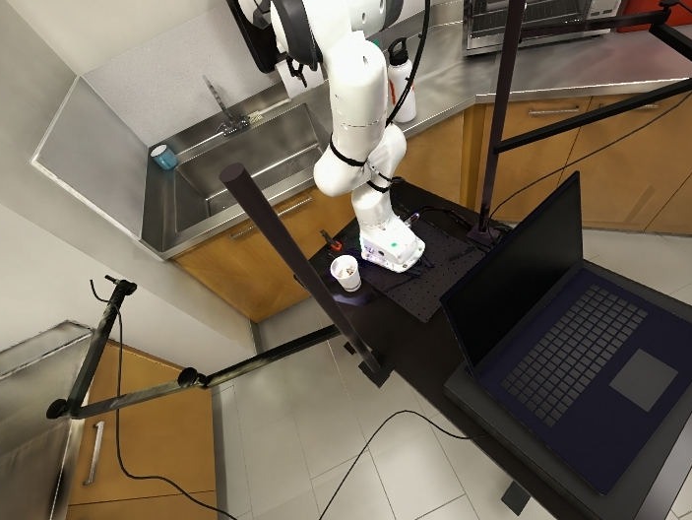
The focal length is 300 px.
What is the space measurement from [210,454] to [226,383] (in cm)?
39.9

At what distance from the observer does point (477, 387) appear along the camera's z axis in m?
0.654

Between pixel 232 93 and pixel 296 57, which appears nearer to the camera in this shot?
pixel 296 57

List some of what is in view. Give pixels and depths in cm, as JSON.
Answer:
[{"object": "laptop", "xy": [531, 325], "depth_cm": 68.3}]

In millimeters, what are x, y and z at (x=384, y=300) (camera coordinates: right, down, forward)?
(123, 132, 944)

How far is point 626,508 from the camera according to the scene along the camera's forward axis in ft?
1.613

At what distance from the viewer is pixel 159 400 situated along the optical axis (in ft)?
4.058

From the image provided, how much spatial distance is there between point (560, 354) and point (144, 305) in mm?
1297

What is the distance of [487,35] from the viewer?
51.68 inches

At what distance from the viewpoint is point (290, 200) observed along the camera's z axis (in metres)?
1.304

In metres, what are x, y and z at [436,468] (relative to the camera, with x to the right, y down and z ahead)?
(0.384, 0.882, 1.227)

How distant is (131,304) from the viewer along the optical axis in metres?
1.072

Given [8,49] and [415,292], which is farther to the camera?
[8,49]

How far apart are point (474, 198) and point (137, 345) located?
6.076 feet

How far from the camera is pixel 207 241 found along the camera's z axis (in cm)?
129.4

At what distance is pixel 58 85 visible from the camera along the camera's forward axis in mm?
1159

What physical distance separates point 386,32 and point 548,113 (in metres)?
0.972

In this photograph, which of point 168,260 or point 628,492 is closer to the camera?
point 628,492
